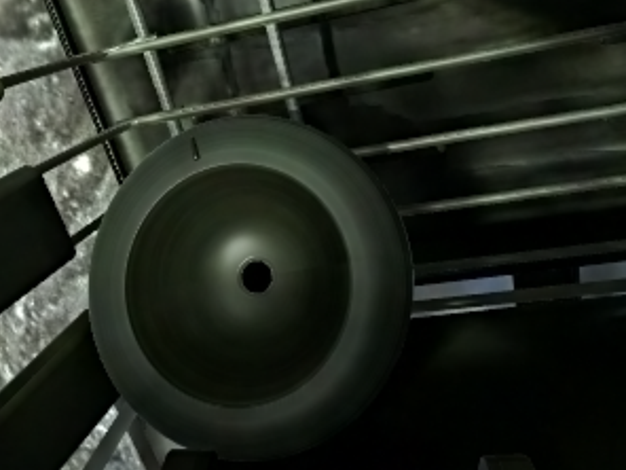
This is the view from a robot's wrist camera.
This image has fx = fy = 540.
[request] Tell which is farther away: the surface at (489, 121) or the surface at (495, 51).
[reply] surface at (489, 121)
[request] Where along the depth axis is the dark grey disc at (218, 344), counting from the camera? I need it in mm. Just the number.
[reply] 154
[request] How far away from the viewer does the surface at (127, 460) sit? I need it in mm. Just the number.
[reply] 363
